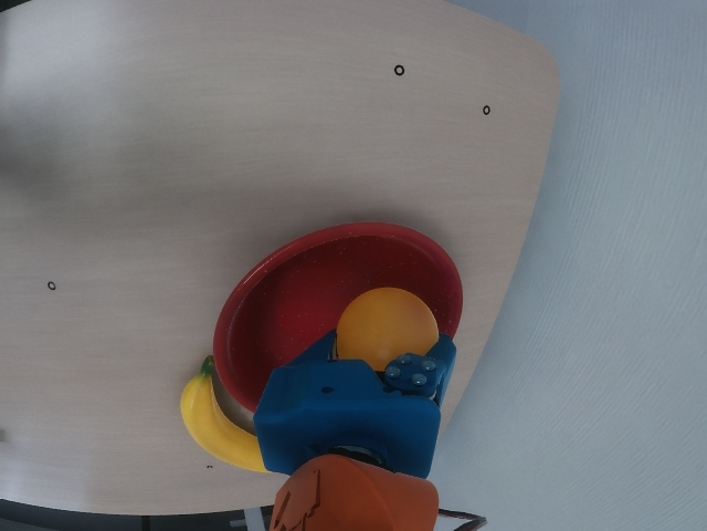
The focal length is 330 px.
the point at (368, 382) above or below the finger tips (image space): below
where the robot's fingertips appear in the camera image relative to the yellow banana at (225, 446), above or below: above
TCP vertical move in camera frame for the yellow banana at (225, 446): down
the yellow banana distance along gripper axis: 6mm
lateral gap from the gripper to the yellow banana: 116mm to the left
